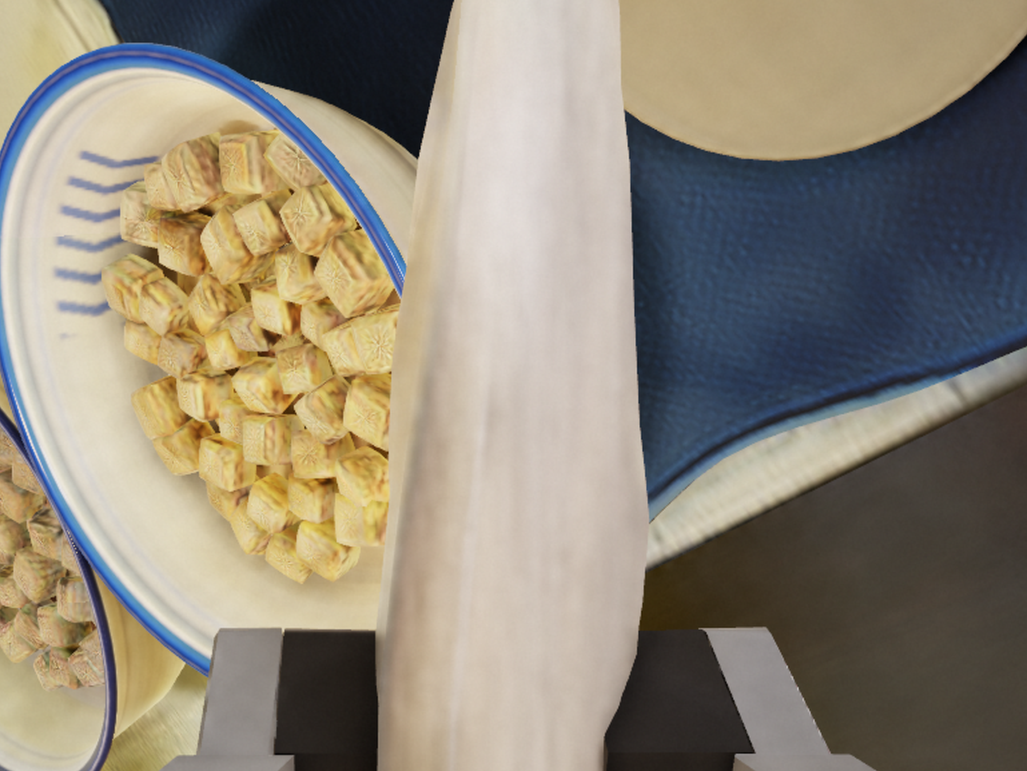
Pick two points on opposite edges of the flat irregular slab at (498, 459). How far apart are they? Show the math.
Real size: about 1.8 cm
Opposite edges: (388, 453), (643, 468)
Size in the image = sqrt((643 - 388)^2 + (468 - 453)^2) = 255 px
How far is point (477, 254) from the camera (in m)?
0.080
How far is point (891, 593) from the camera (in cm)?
124.1
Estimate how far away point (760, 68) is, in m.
0.321
